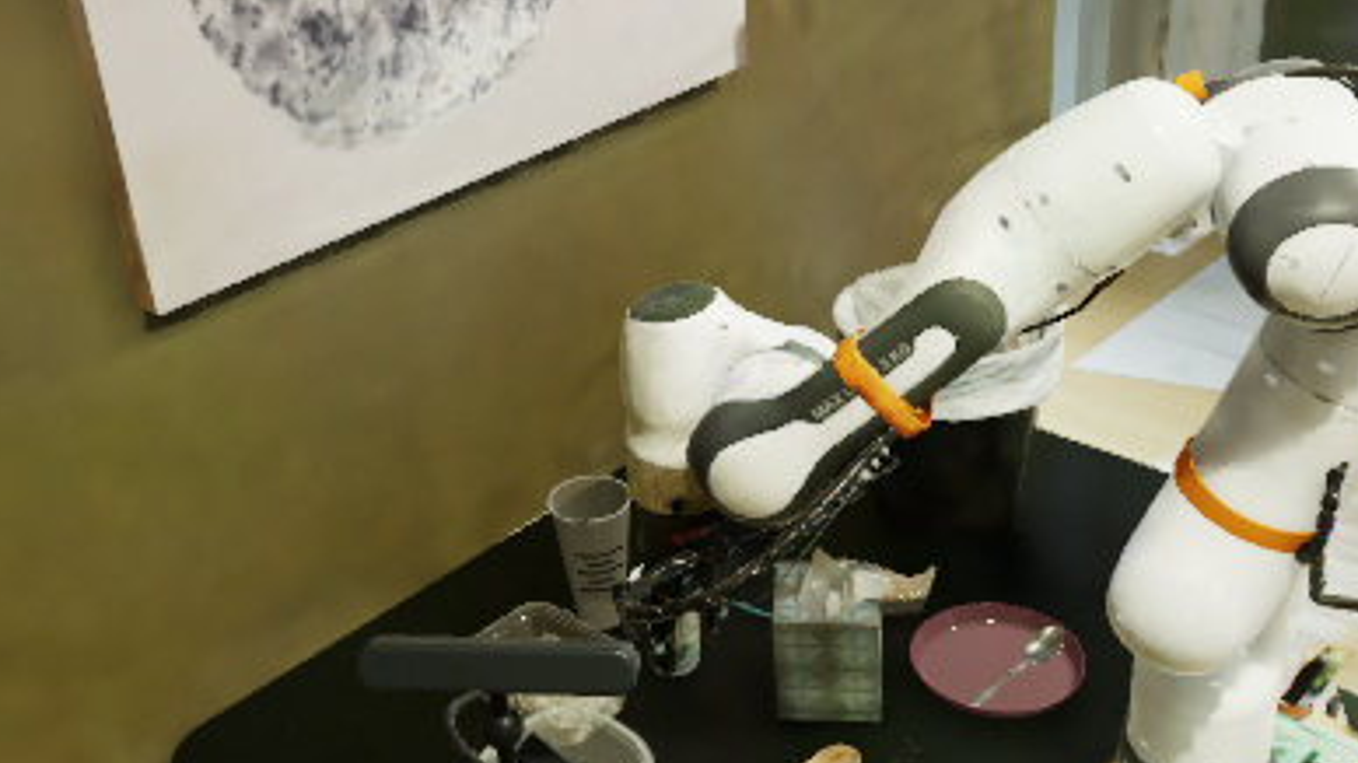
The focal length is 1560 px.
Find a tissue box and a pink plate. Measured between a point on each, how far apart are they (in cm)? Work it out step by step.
Tissue box: at (817, 656), depth ≈ 165.7 cm
Pink plate: at (985, 652), depth ≈ 176.3 cm
Offset across the image ≈ 20.9 cm
Depth offset = 176.3 - 165.7 = 10.6 cm
Total distance = √(offset across the image² + depth offset²) = √(20.9² + 10.6²) = 23.4 cm
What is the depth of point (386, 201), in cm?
173.8
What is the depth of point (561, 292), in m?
2.031
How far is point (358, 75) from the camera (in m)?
1.666
